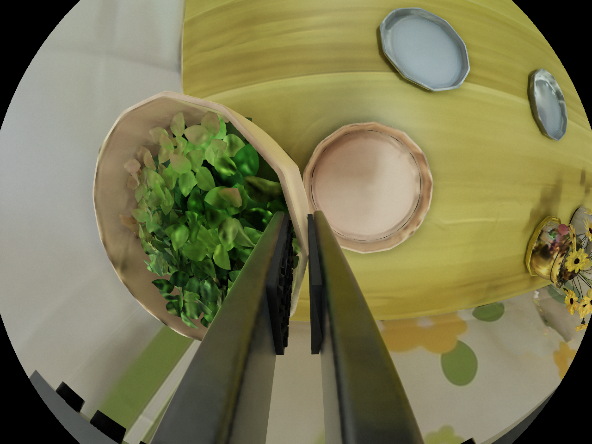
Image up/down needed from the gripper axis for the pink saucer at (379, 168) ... up
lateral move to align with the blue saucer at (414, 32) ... 0.128 m right
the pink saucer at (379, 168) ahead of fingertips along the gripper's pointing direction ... 0.135 m
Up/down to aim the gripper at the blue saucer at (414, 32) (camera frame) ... up
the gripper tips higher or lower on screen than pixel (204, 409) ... higher
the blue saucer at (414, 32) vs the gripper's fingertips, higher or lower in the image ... higher
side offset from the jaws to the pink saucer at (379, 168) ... 0.082 m right
